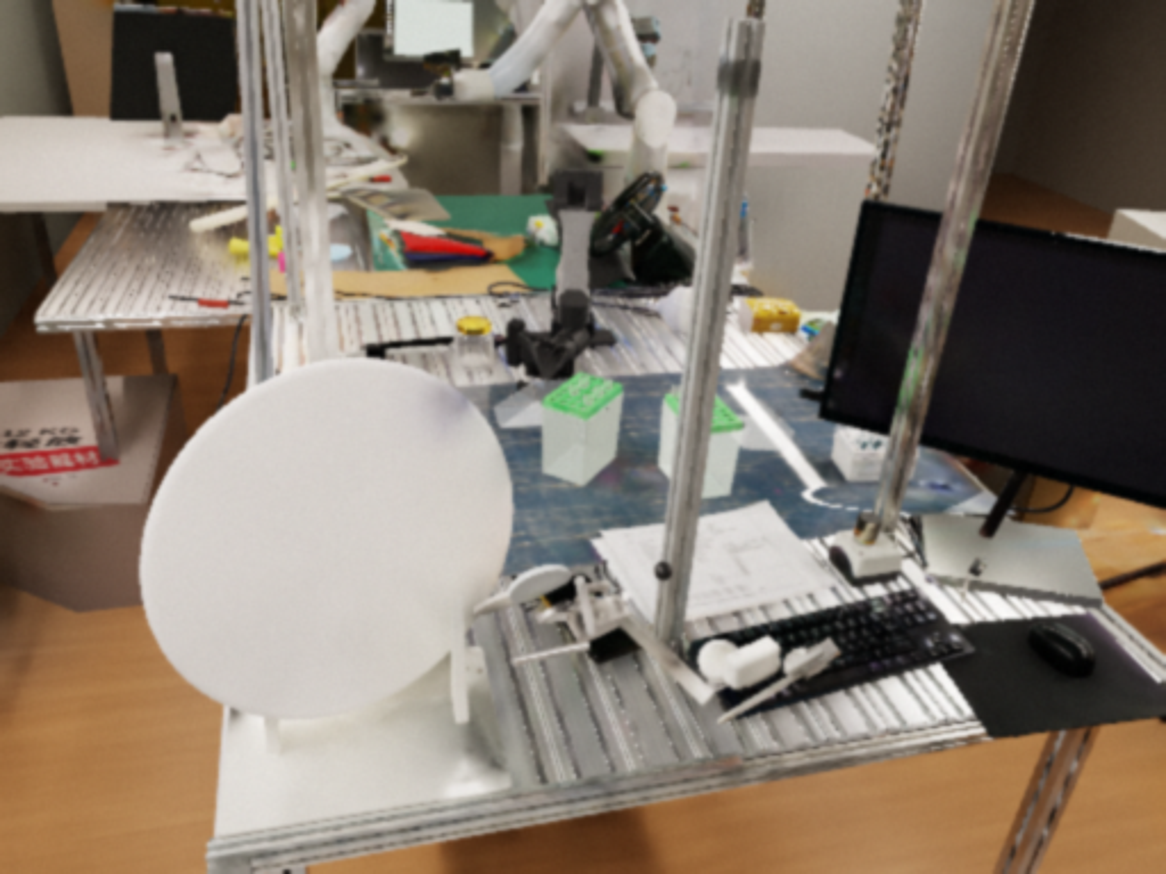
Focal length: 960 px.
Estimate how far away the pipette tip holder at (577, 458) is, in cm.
158.7
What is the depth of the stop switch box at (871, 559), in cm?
134.7
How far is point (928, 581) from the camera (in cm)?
139.3
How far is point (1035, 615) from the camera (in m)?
1.346
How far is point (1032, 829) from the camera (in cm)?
140.8
